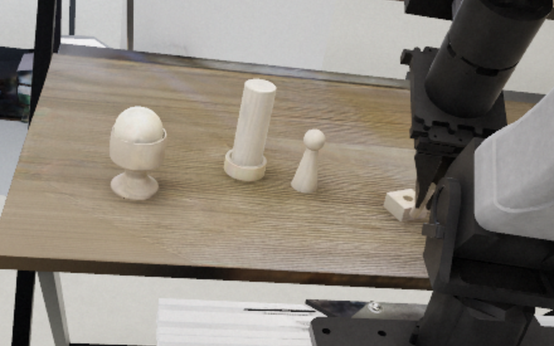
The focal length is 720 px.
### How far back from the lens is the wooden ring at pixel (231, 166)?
The distance between the lens and the wooden ring at pixel (231, 166) is 27 inches.

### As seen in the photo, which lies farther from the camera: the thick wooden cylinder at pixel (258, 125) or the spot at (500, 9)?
Of the pair the thick wooden cylinder at pixel (258, 125) and the spot at (500, 9), the one farther out is the thick wooden cylinder at pixel (258, 125).

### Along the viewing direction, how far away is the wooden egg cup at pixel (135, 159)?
The camera sees the wooden egg cup at pixel (135, 159) at a depth of 24 inches.

